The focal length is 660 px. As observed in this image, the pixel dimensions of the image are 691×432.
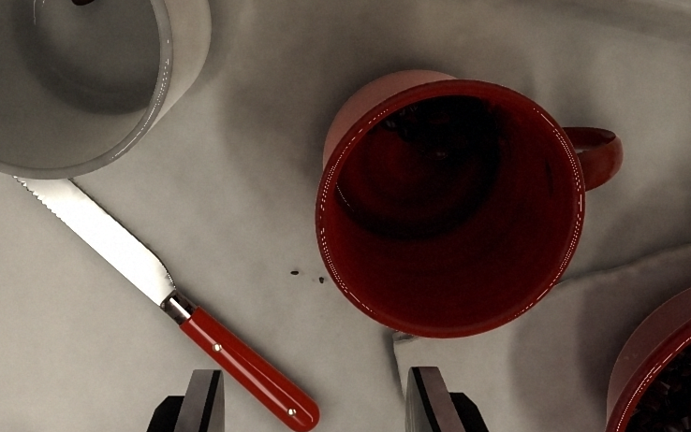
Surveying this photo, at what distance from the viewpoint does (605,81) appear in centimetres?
29.6

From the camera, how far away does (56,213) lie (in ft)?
0.96

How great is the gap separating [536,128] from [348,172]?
98 millimetres

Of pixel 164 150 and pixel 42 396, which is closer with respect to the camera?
pixel 164 150

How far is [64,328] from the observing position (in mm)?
318

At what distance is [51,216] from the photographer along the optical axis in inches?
11.73

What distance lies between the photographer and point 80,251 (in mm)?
305

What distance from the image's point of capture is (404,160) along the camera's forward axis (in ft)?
0.98

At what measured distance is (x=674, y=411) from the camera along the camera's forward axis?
1.133 feet

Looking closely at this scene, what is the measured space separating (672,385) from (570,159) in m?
0.17

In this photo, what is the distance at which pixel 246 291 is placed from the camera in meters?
0.32

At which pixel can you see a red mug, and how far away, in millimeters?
(388, 224), 310 millimeters

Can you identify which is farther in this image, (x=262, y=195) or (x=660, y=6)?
(x=262, y=195)

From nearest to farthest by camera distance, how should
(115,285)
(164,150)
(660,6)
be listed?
(660,6), (164,150), (115,285)

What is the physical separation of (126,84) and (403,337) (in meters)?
0.17

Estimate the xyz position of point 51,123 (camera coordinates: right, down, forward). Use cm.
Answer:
(-10.8, -3.4, 23.7)

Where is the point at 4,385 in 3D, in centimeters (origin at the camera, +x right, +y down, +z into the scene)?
(-17.2, 8.6, 32.6)

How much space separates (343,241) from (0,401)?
0.678 feet

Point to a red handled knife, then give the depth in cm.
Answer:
(55,192), 29.1 cm

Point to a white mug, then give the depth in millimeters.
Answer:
(1, 4), 238 millimeters
